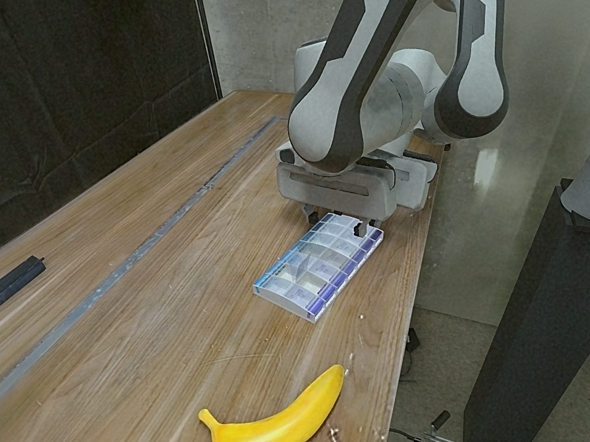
Measured from the camera, the farther of the point at 460,193 and the point at 399,210 is the point at 460,193.
By my estimate, the point at 195,139 is 1091 millimetres from the camera.
As the crow flies, the point at 399,210 to the point at 460,193 is 689 millimetres.
